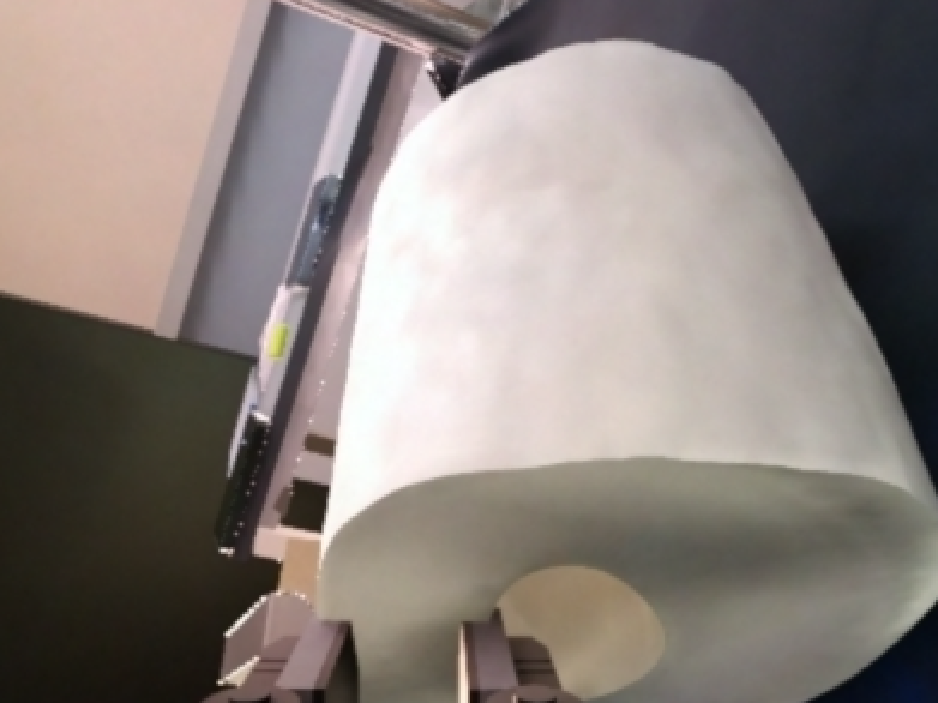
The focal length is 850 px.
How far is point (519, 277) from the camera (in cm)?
13.2
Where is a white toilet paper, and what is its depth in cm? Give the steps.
Pixel: (627, 226)
Edges: (326, 515), (858, 304)
Size in the image = sqrt((858 - 326)^2 + (515 - 304)^2) = 572 px
Physical size ≈ 8.6 cm
Depth = focal length * physical size / size in the image = 850 * 8.6 / 572 = 12.8 cm
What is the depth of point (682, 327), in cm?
12.0
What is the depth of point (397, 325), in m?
0.141
